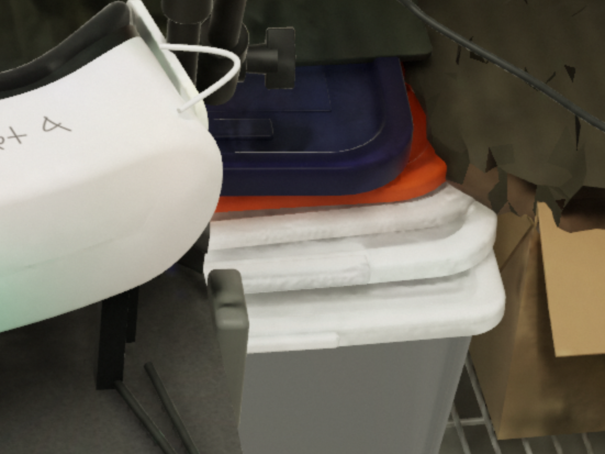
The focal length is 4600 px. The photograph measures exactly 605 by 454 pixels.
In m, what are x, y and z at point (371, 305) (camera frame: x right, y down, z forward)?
(0.043, 0.048, 2.845)

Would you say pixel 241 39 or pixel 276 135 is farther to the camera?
pixel 276 135

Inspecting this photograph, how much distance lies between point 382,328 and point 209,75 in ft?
2.22

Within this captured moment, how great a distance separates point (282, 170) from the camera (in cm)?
282.2

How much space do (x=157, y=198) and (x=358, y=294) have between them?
858 mm

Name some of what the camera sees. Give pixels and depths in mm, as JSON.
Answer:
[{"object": "virtual reality headset", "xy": [85, 187], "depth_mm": 1973}]

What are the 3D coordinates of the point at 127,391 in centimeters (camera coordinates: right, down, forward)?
(-8.0, 7.5, 209.6)

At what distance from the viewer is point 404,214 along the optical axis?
2.87 meters

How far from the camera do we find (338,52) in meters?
2.91

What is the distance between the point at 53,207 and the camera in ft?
6.47

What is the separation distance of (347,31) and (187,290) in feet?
2.59

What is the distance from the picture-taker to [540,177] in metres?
2.85

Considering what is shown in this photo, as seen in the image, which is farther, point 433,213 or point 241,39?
point 433,213

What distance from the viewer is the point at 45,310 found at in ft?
6.62

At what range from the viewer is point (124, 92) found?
2002mm

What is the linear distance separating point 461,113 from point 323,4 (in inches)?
4.86

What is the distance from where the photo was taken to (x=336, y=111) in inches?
113.25
